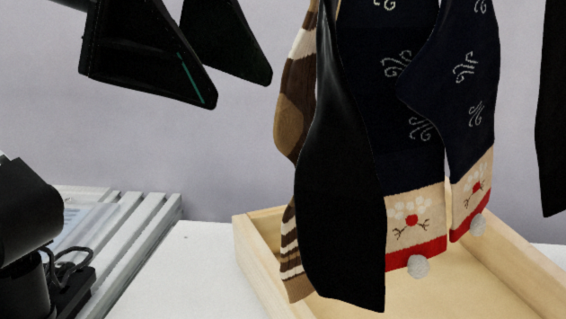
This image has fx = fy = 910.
The navy sock @ (x=465, y=43) is at a depth of 62.1 centimetres.
The black sock @ (x=326, y=219) lies at roughly 59.1 centimetres from the camera.
Of pixel (x=119, y=66) and pixel (x=2, y=18), the one sitting further away is pixel (x=2, y=18).
